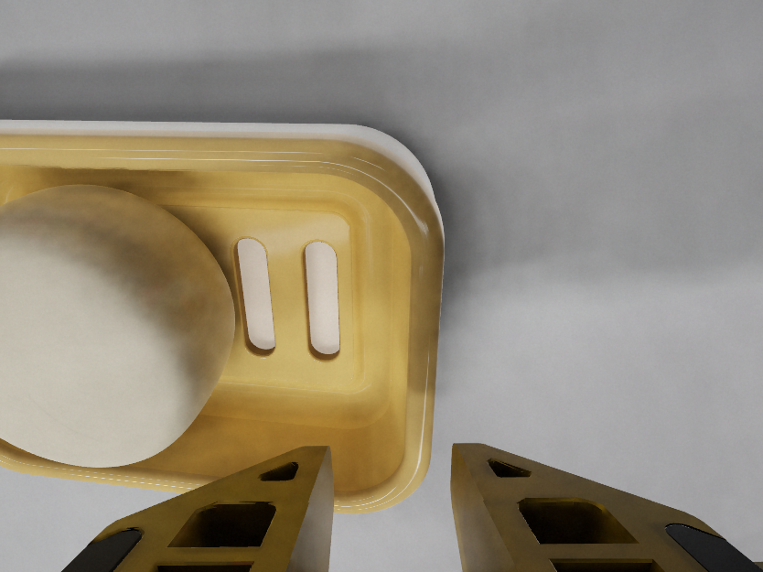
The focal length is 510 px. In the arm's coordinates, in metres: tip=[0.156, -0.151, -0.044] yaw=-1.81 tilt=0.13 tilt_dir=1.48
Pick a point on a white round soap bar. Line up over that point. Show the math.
White round soap bar: pixel (37, 327)
Where the gripper would land: (401, 377)
Offset right in the picture ≈ -0.069 m
Offset up in the picture ≈ 0.022 m
Picture right, in the arm's axes = (cos(yaw), sin(yaw)) = (cos(-1.81), sin(-1.81)) = (-0.237, -0.972)
Picture up, in the arm's axes = (-sin(yaw), cos(yaw)) = (0.972, -0.237)
Move = offset right × picture right + offset up × picture up = -0.069 × (-0.237, -0.972) + 0.022 × (0.972, -0.237) = (0.038, 0.062) m
New position = tip + move = (0.156, -0.151) + (0.038, 0.062) = (0.194, -0.089) m
Length of the move = √(0.038² + 0.062²) = 0.073 m
Lined up before the move (within 0.02 m)? 0.073 ≥ 0.02, so no
